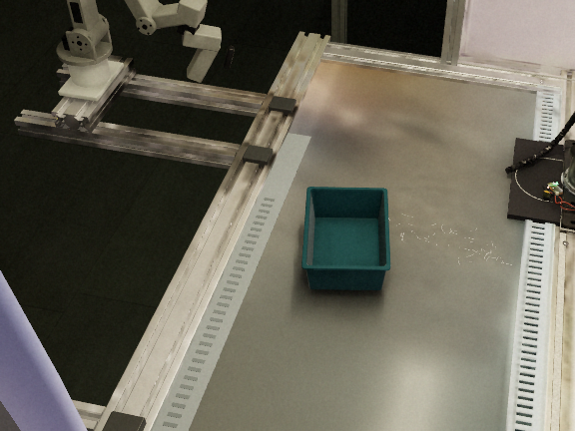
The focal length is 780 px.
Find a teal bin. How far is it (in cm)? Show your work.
Position in the image: (355, 237)
Endpoints: (303, 237), (389, 239)
Apparent size = sqrt((389 - 303)**2 + (239 - 237)**2) = 86 px
Real size ~ 10.9 cm
Depth = focal length * real size / apparent size = 780 * 10.9 / 86 = 98.9 cm
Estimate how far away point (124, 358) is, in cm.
182.5
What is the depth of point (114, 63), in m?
1.274
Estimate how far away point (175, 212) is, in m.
2.180
